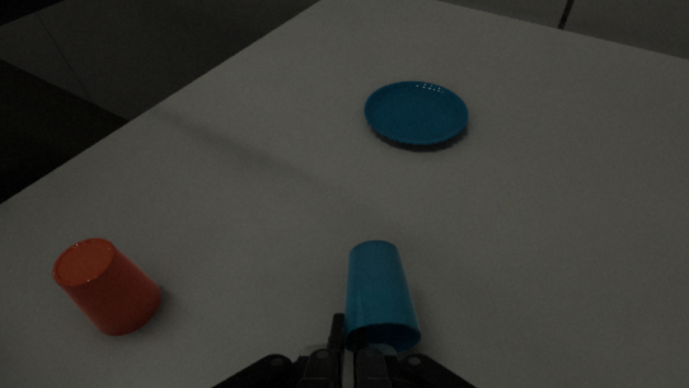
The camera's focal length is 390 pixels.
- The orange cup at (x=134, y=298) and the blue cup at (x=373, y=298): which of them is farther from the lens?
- The orange cup.
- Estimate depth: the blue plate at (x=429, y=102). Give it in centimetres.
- ~39.2 cm.
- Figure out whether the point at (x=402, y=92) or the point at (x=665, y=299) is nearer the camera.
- The point at (x=665, y=299).
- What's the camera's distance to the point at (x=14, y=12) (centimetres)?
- ~33.7 cm.
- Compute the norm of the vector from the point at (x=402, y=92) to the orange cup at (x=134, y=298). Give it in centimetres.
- ~29.8 cm.
